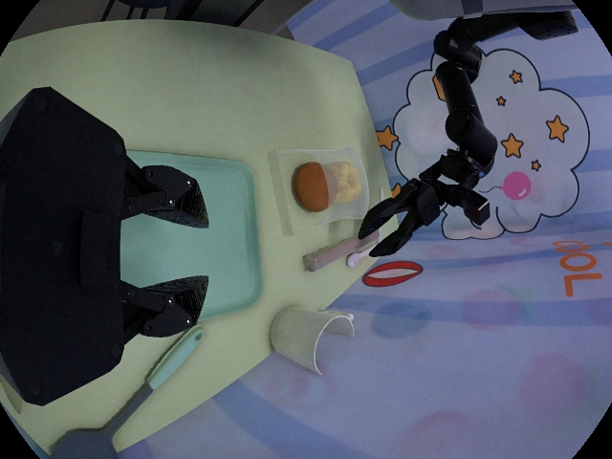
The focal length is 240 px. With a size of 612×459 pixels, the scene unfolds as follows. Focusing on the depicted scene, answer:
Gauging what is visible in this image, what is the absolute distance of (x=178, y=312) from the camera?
4.76 inches

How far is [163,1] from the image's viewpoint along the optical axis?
1.448 ft

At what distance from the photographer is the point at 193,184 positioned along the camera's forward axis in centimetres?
14.6

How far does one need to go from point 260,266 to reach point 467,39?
66.8 cm

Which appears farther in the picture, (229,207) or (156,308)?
(229,207)

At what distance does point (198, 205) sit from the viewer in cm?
15.6

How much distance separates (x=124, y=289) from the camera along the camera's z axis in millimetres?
79

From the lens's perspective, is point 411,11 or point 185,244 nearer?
point 411,11

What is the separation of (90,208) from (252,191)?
0.31 meters

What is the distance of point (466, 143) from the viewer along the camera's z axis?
38.3 centimetres

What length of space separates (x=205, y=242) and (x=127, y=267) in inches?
4.38

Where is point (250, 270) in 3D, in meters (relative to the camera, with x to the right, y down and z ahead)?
(-0.085, 0.061, 0.356)

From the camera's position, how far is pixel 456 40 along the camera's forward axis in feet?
1.20

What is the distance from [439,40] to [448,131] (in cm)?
26.6

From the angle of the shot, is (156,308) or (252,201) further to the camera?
(252,201)

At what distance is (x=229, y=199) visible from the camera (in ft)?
1.11

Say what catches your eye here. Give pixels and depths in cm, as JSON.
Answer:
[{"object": "pink rolling pin", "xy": [315, 261], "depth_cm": 42.0}, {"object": "white mug", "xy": [295, 325], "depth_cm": 34.6}, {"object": "clear plastic bag", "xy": [353, 188], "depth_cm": 44.8}]

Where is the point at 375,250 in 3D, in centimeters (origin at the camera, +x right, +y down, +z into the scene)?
(13.7, 4.1, 46.5)
